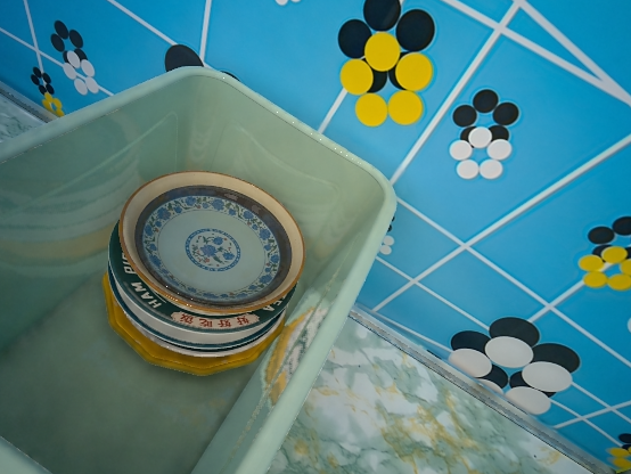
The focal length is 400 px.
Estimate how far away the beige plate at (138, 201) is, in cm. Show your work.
Actual span: about 17.5 cm
Edge pixels: (121, 242), (303, 242)
Span in the image = 303 - 121 = 182 px
Distance = focal length * actual span / span in the image = 400 * 17.5 / 182 = 38.5 cm
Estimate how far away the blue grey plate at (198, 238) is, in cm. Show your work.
Actual span: about 15.0 cm
Edge pixels: (136, 220), (289, 271)
Span in the image = sqrt((289 - 136)^2 + (271 - 220)^2) = 161 px
Distance = focal length * actual span / span in the image = 400 * 15.0 / 161 = 37.3 cm
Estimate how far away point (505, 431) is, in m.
0.51
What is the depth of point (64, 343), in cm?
38.3
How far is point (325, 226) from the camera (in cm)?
46.5
